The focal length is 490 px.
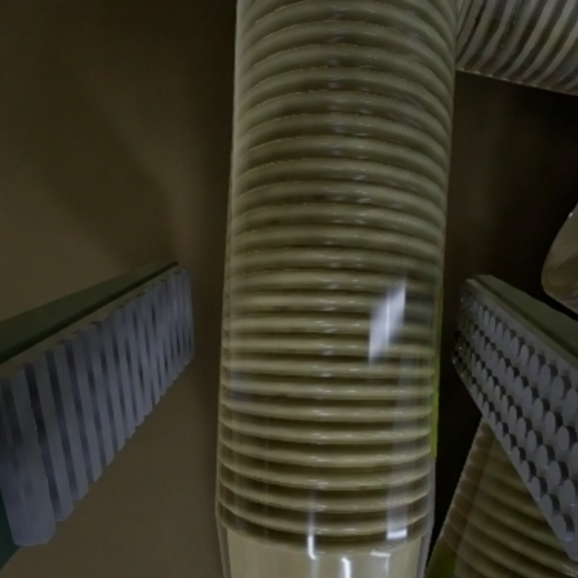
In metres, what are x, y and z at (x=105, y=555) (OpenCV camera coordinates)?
(-0.052, 0.076, 0.135)

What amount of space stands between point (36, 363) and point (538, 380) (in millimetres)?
65

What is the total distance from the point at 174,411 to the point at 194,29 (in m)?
0.108

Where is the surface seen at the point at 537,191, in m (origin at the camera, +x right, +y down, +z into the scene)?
(0.076, -0.029, 0.147)

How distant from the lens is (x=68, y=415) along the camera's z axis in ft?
0.211

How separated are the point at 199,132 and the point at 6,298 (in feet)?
0.231

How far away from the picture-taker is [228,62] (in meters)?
0.154

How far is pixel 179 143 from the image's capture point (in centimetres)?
15.1

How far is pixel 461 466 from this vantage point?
0.447ft

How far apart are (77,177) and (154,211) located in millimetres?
22

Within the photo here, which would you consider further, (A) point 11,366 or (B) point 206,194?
(B) point 206,194

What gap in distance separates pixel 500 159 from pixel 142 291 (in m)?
0.114

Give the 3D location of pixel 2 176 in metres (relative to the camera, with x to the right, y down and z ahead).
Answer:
(-0.077, -0.029, 0.150)

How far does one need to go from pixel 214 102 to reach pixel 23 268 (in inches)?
2.78

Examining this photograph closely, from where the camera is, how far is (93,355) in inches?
2.80

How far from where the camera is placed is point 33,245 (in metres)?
0.147

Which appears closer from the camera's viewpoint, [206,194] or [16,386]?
[16,386]

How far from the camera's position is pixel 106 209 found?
0.149m

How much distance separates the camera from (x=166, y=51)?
0.154 meters

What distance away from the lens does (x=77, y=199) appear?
149mm
